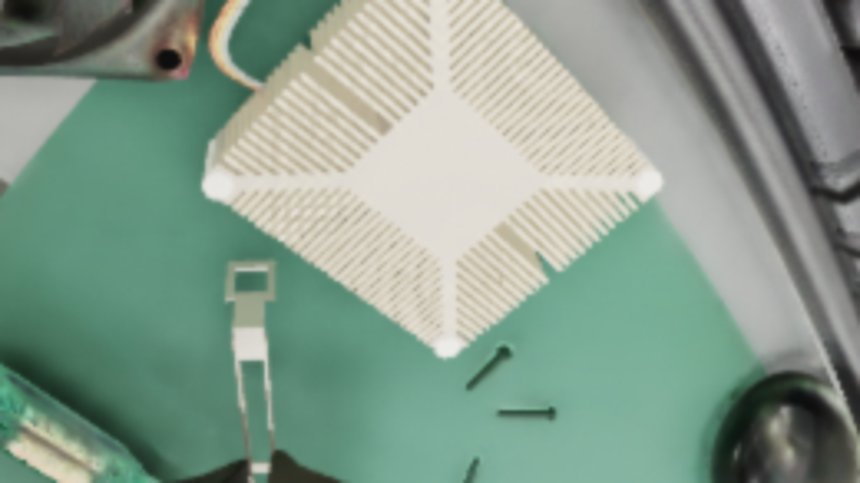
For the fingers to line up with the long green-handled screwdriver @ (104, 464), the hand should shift 2 in left.
